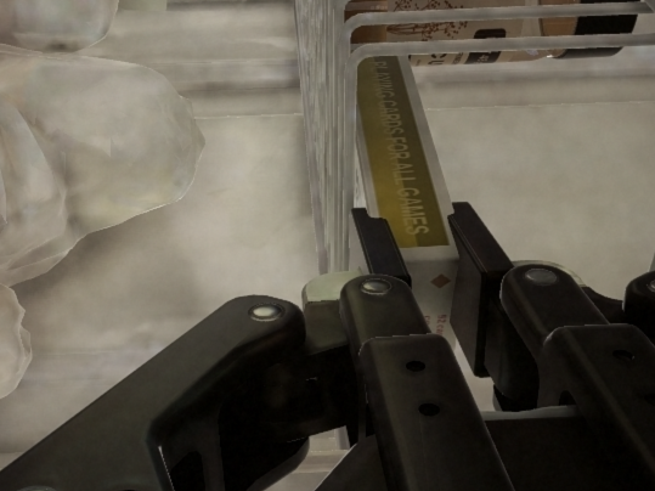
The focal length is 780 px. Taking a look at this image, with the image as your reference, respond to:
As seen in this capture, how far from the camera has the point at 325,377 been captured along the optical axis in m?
0.122

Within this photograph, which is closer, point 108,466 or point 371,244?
point 108,466

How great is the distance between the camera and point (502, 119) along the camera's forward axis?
0.346 m

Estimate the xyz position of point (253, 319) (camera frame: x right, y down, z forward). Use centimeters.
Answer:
(-1.1, 1.1, 11.8)

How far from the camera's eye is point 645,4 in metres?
0.157

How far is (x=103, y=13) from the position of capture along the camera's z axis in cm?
28.7

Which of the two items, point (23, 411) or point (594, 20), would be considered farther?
point (594, 20)

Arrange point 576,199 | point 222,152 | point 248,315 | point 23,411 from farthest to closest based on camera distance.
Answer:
point 222,152 > point 576,199 > point 23,411 > point 248,315

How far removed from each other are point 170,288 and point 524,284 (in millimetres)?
164

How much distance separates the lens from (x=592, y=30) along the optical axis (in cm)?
26.0

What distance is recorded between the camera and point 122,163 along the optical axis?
0.251 meters

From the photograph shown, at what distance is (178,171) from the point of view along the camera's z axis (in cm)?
26.4

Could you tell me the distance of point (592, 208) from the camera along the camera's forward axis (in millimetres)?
301

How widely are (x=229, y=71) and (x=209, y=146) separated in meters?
0.063

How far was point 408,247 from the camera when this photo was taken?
155 mm

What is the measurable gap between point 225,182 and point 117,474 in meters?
0.231

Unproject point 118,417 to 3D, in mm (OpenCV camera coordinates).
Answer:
(-26, 21, 96)

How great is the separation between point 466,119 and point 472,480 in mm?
282

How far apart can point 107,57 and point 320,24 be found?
18.8 cm

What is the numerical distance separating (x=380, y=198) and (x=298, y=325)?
0.179ft

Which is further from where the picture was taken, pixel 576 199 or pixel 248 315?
pixel 576 199

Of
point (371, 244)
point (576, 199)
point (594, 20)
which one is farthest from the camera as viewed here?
point (576, 199)

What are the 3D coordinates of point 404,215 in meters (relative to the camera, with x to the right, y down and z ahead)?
(0.016, -0.006, 0.162)
